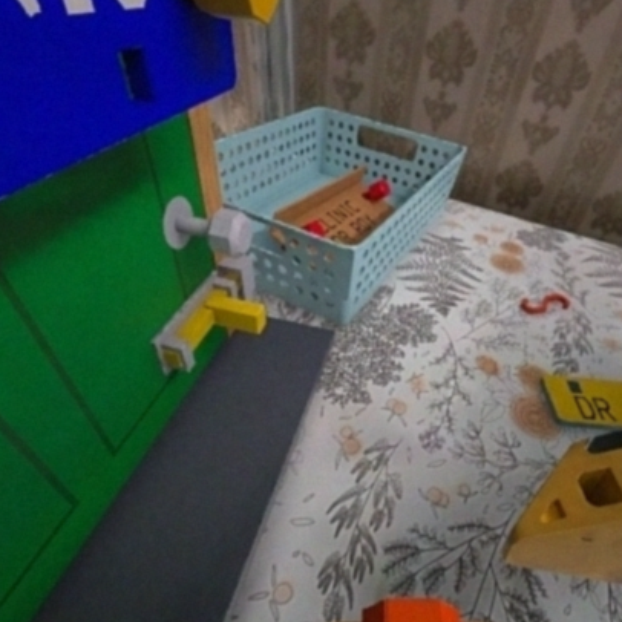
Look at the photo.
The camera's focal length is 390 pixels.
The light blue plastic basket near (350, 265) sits 28 centimeters from the camera.
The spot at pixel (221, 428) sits 24 centimeters from the camera.
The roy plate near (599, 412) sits 26 centimeters from the camera.
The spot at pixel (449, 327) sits 34 centimeters from the camera.
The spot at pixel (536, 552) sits 9 centimeters from the camera.
